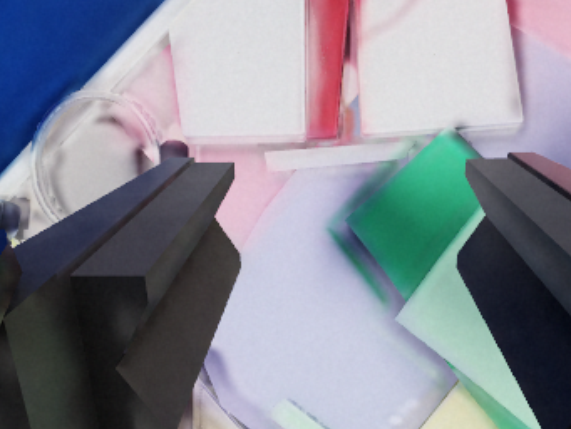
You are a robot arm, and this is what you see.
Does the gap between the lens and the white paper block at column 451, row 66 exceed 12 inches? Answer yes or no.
No.

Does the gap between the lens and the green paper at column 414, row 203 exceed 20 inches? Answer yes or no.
No.

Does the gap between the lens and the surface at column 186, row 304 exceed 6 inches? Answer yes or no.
No.

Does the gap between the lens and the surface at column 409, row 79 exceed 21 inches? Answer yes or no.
No.

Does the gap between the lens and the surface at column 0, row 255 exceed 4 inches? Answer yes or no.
No.

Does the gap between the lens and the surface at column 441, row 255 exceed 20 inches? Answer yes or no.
No.

